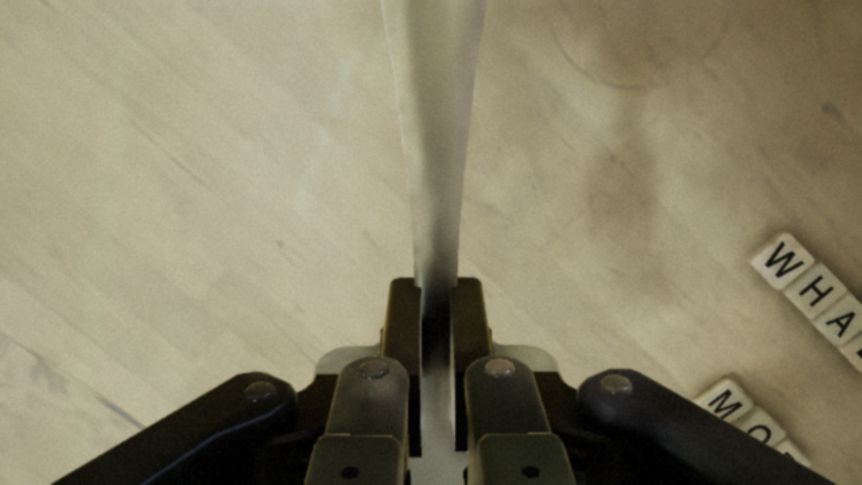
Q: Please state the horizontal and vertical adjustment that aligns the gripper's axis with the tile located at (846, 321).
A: Shift 6.8 inches to the right and 2.6 inches down.
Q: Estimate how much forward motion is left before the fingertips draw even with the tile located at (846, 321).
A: Something like 4.6 inches.
